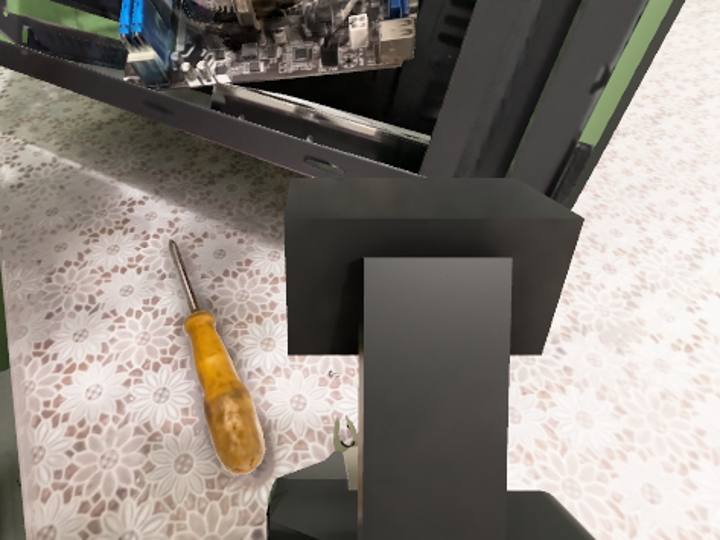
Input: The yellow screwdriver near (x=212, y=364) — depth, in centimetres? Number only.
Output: 21.2
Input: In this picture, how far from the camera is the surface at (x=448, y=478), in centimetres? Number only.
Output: 6.0
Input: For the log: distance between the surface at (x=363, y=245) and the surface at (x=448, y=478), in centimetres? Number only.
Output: 3.4
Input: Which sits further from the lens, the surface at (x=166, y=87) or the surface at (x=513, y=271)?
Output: surface at (x=166, y=87)
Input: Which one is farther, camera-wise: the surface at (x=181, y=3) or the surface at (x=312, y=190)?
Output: surface at (x=181, y=3)
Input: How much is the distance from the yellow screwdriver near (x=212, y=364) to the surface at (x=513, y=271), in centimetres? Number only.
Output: 18.6
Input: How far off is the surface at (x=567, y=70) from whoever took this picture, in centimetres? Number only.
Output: 15.2
